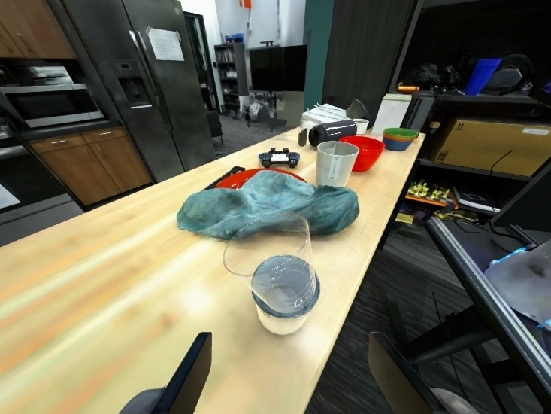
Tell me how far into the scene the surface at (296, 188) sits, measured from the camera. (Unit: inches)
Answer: 17.3 inches
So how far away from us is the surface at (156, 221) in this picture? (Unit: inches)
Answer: 15.5 inches
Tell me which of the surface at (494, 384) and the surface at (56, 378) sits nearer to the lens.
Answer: the surface at (56, 378)
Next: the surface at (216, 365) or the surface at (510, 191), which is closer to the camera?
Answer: the surface at (216, 365)
